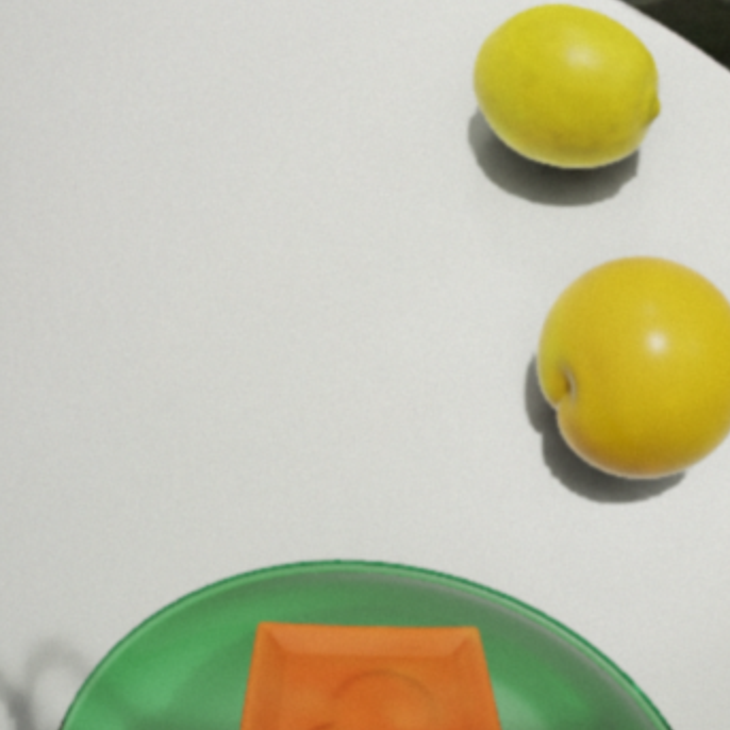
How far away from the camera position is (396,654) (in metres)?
0.169

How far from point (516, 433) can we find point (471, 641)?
0.249 ft

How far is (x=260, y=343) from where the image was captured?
0.254m

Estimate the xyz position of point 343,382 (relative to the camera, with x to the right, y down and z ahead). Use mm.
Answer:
(-7, 6, 244)

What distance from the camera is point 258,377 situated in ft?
0.824

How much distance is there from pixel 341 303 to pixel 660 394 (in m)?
0.118

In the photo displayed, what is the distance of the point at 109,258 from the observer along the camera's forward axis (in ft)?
0.915

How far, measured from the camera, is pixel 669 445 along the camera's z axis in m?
0.172

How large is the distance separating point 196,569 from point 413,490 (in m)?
0.078

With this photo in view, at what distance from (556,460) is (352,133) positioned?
14.0cm

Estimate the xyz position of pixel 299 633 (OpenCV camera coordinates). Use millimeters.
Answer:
(-16, 65, 171)

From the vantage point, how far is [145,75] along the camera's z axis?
30.0cm

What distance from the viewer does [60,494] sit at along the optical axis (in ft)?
0.848

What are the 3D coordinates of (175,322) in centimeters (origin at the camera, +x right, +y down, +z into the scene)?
(-6.9, -1.5, 26.4)

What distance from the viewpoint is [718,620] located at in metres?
0.197

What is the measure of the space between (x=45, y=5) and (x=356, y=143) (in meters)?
0.208

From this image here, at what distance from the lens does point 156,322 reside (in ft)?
0.873
